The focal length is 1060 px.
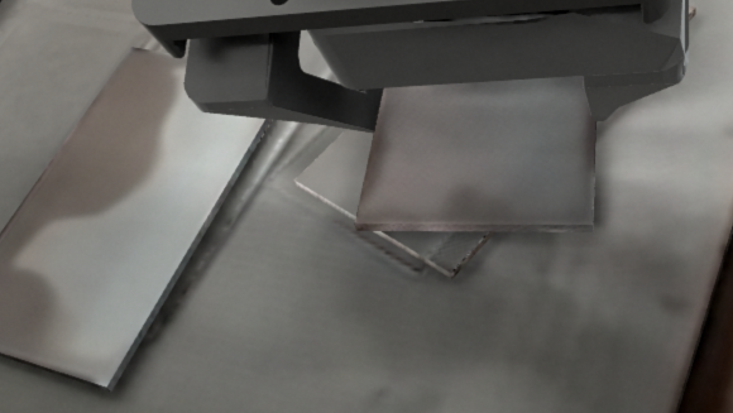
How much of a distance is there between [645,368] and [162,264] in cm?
13.5

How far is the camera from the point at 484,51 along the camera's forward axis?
21.0 centimetres

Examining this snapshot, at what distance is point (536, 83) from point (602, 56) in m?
0.093

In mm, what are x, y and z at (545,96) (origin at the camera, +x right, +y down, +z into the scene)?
(49, -30, 294)

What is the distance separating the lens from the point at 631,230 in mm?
277

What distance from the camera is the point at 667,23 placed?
19.8cm

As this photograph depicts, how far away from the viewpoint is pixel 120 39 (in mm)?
376

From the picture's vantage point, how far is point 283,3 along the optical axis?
0.683 ft

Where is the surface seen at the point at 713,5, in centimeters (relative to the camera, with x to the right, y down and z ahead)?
(10.4, -6.0, 32.1)

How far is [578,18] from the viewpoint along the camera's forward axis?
0.200 m

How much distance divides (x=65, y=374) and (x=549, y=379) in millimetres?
128

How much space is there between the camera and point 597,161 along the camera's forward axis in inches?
11.59

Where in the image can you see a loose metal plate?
(70,317)

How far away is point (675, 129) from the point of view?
0.295 metres
